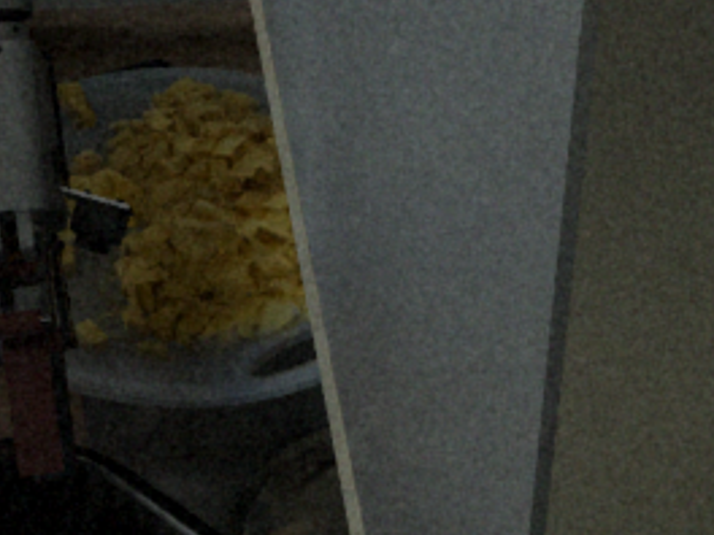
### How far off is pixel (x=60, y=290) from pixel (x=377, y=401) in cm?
56 cm

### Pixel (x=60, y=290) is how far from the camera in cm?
130 cm

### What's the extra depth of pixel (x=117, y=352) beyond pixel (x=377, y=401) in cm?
86 cm

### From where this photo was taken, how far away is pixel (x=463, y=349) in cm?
61 cm

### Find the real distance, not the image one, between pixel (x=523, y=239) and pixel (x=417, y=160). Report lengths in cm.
13 cm

